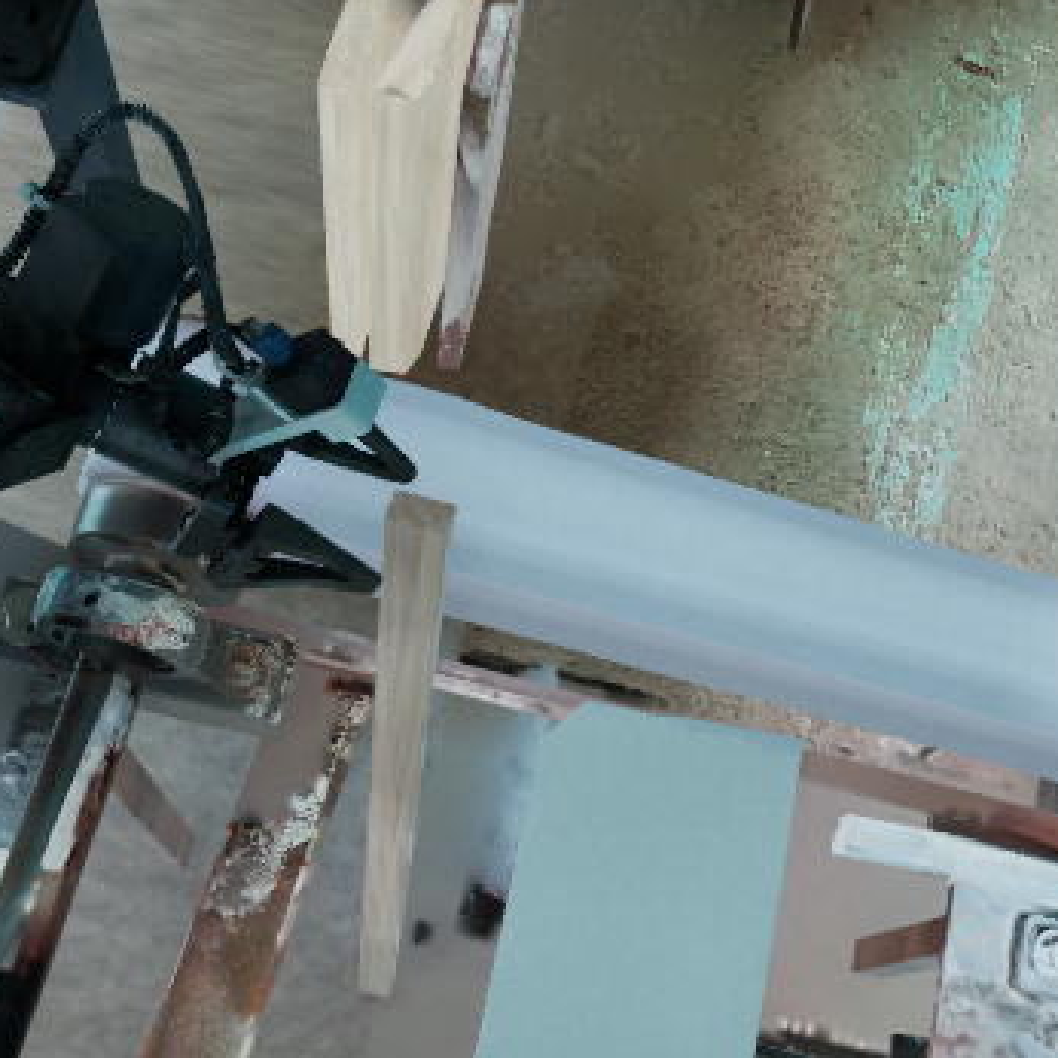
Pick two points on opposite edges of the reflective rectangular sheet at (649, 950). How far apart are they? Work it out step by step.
True size ≈ 17.4 cm
Endpoints: (503, 926), (768, 970)
Size in the image = √((768 - 503)² + (970 - 926)²) = 269 px
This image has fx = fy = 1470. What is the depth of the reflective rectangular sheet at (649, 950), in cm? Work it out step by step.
Depth = focal length × true size / size in the image = 1470 × 17.4 / 269 = 95.1 cm
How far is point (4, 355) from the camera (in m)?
0.68
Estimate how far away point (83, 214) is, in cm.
65.5
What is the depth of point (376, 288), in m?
1.62
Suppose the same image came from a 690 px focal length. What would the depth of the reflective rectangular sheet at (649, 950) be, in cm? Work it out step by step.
Depth = focal length × true size / size in the image = 690 × 17.4 / 269 = 44.6 cm
